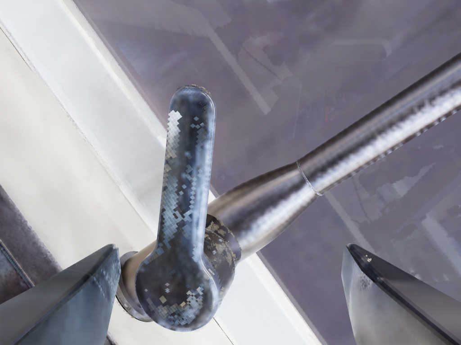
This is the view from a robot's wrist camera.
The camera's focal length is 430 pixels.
- What's the spacing between the jaw tips and the faucet seen at (x=251, y=211)?
- Around 12.2 centimetres.
- what correction lines the end effector up with the faucet handle seen at (x=171, y=276)? horizontal and vertical
- Left: 2.8 centimetres / down: 4.7 centimetres.
- Must the end effector translate rightward to align with the point at (x=144, y=307)? Reply YES or NO.
- NO.
- how much do we translate the arm in the plane perpendicular to the gripper's axis to target the point at (x=38, y=13)
- Left: 14.6 centimetres / up: 6.8 centimetres.
- With 9.6 centimetres more along my pointing direction, would I still be short of the faucet handle seen at (x=171, y=276)? Reply YES or NO.
- NO.
- Please find the distance between the point at (x=37, y=242) and the gripper's fingertips.
- Around 16.8 centimetres.
- Along the approach vector, what's the offset from the TCP to the point at (x=144, y=307)?
- Around 7.2 centimetres.
